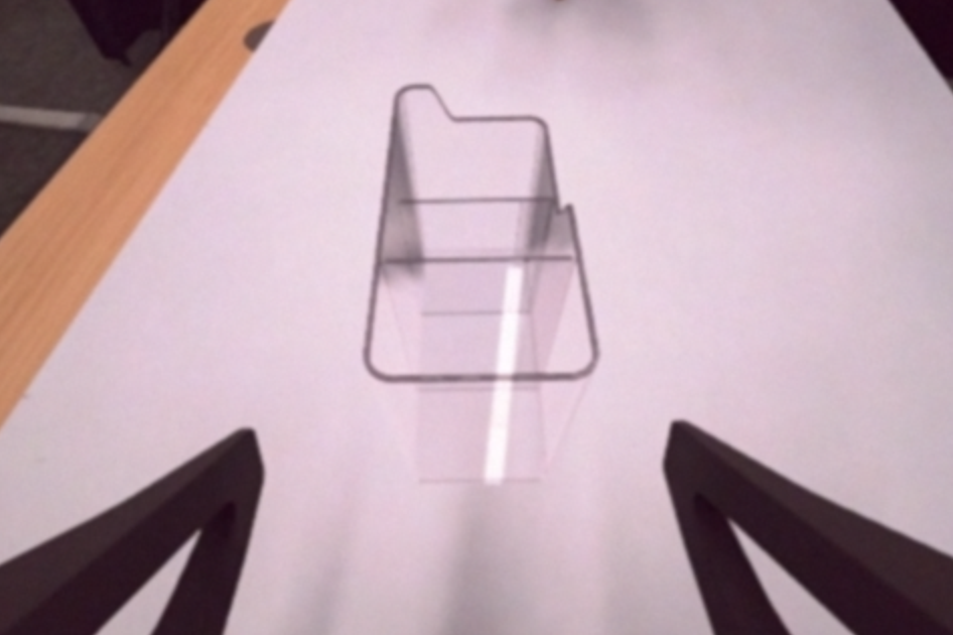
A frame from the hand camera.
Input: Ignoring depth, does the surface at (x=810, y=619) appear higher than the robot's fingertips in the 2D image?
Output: nope
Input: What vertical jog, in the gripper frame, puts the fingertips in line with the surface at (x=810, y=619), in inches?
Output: 4.0in down
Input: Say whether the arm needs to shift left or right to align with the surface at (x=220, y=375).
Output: left
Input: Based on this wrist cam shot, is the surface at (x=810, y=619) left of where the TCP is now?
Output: nope
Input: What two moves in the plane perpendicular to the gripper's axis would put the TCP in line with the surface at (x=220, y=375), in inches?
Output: 4.4in left; 2.5in down
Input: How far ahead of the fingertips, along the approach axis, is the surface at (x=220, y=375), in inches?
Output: 4.5in
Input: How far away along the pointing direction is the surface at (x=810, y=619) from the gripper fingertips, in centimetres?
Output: 2.3cm
